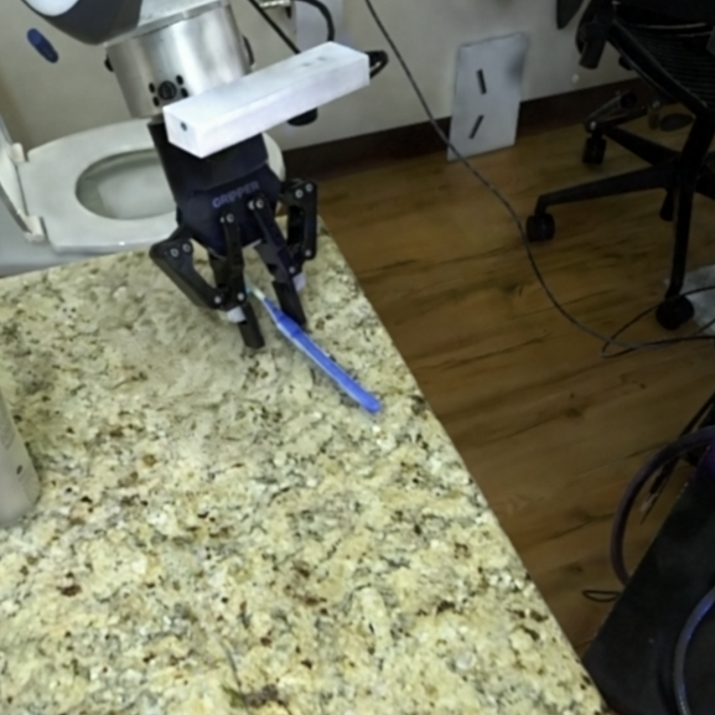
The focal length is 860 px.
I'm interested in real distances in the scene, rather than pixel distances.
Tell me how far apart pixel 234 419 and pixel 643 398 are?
4.364ft

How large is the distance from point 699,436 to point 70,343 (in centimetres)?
54.2

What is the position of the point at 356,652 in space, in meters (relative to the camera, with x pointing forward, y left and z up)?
(0.501, 0.001, -0.175)

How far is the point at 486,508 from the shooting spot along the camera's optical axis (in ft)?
1.893

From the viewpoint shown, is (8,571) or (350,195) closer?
(8,571)

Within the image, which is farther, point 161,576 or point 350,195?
point 350,195

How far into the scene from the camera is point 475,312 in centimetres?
191.1

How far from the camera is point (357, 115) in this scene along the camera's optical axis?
83.74 inches

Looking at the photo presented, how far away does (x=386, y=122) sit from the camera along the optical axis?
2174 mm

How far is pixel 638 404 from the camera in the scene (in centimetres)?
175.7

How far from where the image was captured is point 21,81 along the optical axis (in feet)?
5.697

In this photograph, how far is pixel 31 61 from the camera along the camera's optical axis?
1718 millimetres

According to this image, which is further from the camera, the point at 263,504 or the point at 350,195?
the point at 350,195

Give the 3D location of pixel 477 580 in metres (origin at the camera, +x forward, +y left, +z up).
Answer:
(0.538, -0.075, -0.141)

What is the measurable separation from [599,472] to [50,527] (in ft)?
4.186

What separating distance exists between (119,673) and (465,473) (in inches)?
10.30

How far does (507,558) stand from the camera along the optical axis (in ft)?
1.806
